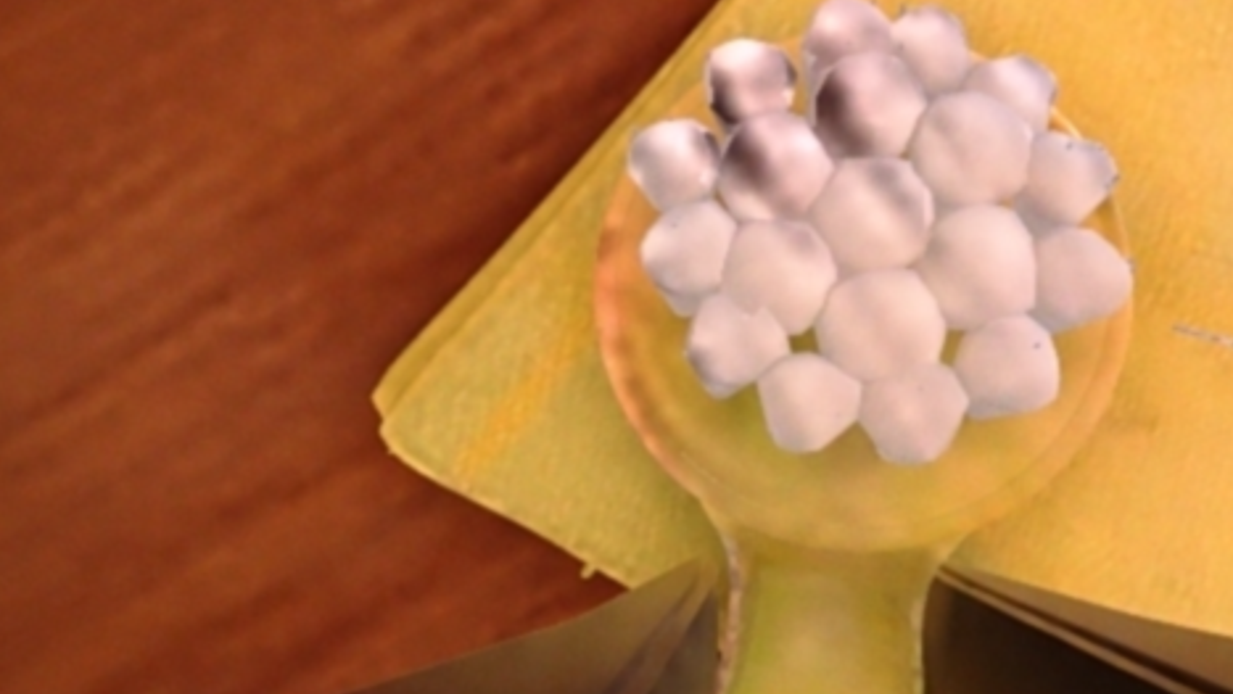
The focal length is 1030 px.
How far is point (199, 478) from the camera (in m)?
0.11
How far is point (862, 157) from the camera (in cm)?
6.6
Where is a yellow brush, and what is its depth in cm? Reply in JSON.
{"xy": [922, 191], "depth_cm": 6.5}
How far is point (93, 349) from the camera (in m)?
0.11
